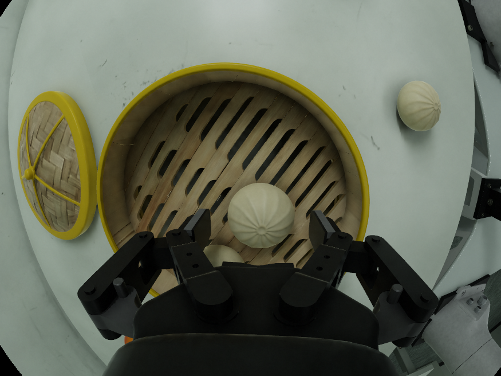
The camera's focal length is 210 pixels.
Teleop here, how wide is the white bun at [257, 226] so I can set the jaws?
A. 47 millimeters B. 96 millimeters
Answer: A
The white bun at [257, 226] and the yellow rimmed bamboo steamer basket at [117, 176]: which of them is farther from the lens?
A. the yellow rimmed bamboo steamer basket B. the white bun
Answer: A
